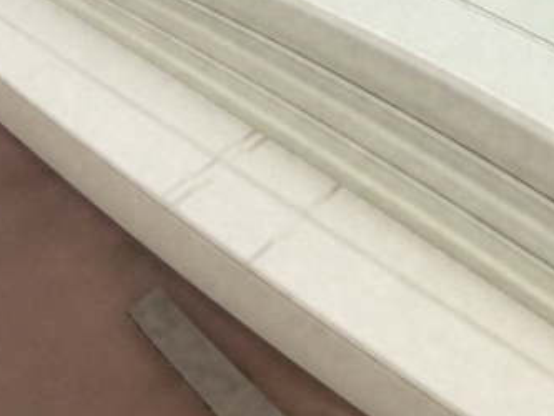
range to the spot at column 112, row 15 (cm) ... 24.8
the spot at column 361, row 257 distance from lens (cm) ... 18.5
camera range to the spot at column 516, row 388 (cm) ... 15.5
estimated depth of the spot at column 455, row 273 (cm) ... 18.1
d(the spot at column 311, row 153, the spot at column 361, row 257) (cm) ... 4.2
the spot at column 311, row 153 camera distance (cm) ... 20.5
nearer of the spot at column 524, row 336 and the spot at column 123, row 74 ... spot at column 524, row 336
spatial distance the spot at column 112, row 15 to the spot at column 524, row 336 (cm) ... 20.7
